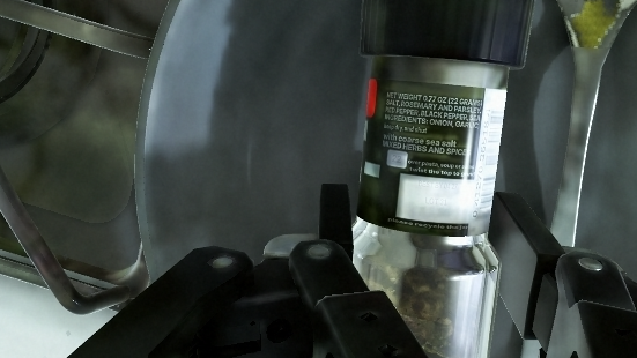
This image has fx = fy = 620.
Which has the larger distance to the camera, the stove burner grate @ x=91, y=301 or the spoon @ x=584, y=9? The stove burner grate lies farther out.
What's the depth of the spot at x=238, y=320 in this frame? About 115 mm.
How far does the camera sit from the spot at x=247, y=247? Somewhere near 193 mm.
